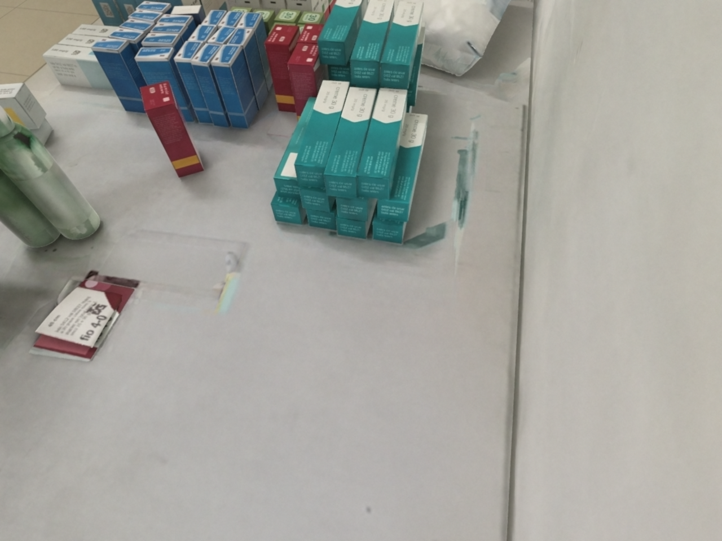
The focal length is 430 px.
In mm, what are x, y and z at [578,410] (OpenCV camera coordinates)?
(130, 84, 258)

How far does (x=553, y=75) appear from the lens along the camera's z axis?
0.529 m

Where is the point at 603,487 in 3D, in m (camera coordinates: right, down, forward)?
(0.118, 0.106, 0.210)

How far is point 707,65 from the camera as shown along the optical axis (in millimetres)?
189

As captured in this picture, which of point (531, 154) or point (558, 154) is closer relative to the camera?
point (558, 154)

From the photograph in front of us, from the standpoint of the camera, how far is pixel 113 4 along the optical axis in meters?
0.712

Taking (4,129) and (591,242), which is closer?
(591,242)

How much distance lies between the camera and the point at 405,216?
46.7 centimetres

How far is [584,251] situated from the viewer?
0.987 ft

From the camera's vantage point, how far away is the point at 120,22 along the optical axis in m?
0.736

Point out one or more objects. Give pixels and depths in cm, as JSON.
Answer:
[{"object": "green bottle", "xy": [71, 205], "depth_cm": 47.6}, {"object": "dark red box", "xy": [176, 126], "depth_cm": 51.4}, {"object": "teal box", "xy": [384, 164], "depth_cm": 44.0}]

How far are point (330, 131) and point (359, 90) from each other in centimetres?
8.1

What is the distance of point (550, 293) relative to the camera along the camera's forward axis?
36.3 centimetres

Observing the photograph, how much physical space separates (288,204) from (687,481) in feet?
1.392

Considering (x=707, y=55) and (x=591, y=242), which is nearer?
(x=707, y=55)

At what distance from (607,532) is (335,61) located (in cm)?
53.5

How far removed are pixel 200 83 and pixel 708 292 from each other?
1.955ft

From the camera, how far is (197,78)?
0.569m
